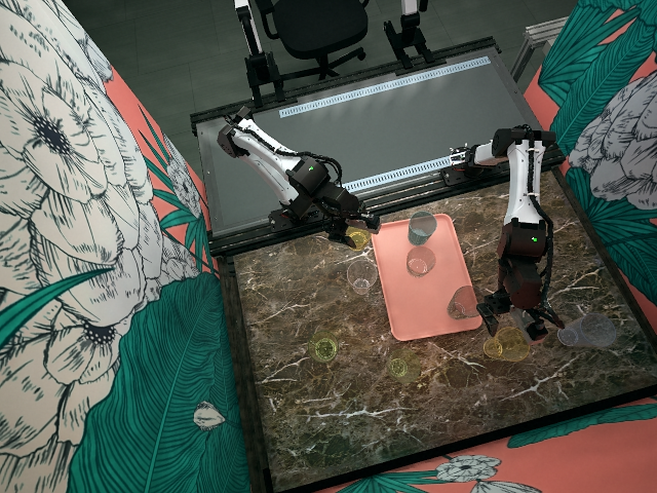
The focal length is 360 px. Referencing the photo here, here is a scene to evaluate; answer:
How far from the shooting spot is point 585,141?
44.18 inches

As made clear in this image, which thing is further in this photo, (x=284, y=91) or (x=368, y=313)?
(x=284, y=91)

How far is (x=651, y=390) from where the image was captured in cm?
100.2

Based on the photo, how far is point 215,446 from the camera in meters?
0.85

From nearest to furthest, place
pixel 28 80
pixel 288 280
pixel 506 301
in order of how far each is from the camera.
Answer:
pixel 28 80, pixel 506 301, pixel 288 280

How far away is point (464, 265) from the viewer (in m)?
1.11

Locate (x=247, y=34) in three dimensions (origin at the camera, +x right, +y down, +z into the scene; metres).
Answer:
(-0.263, -0.693, 1.172)

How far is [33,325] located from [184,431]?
405 mm

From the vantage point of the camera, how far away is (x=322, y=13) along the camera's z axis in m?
1.96

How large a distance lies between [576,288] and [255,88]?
133.9cm

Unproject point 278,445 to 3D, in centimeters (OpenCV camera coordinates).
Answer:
(-13.7, 54.5, 98.5)

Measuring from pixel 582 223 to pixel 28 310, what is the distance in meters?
1.39

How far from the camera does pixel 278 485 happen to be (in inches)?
37.45

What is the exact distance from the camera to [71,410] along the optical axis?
45.9 centimetres

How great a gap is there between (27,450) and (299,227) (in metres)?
0.90

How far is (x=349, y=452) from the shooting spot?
96.6 cm
